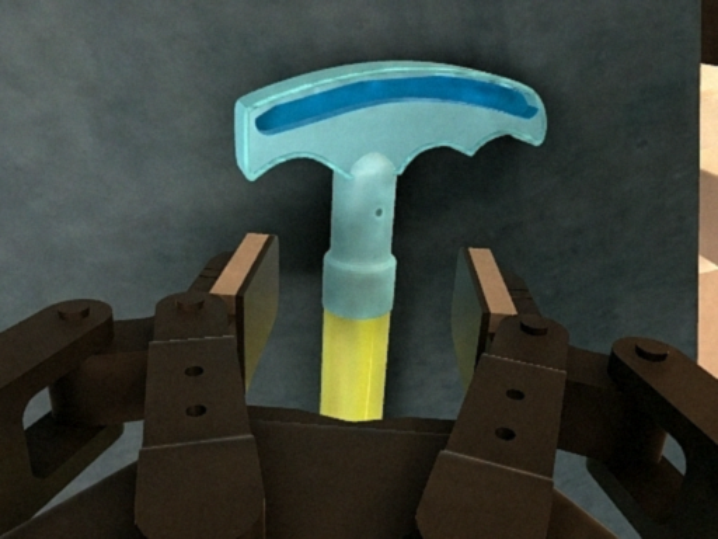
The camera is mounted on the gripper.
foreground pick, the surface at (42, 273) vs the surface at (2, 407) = surface at (2, 407)
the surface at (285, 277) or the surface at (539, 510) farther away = surface at (285, 277)
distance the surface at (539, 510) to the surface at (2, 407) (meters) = 0.07
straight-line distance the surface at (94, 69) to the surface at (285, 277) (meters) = 0.07
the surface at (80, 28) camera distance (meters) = 0.15
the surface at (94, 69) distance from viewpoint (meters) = 0.16
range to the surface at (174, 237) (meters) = 0.17
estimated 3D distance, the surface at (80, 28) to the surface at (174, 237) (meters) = 0.05
